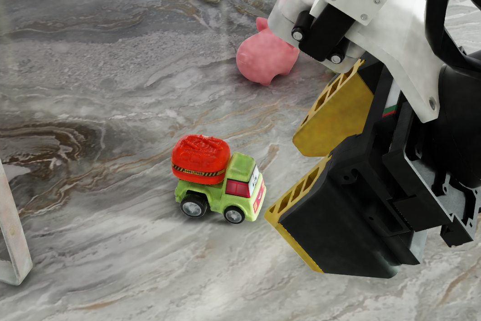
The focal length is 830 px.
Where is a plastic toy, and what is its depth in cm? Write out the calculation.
Position in the image: (206, 170)
Edges: (172, 172), (265, 186)
Size in the image = √((265 − 172)² + (186 − 172)²) = 94 px
Real size ≈ 5.1 cm
Distance = focal length × real size ÷ size in the image = 830 × 5.1 ÷ 94 = 45.0 cm
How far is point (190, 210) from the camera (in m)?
0.436
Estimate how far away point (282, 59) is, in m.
0.521
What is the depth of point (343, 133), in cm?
43.2
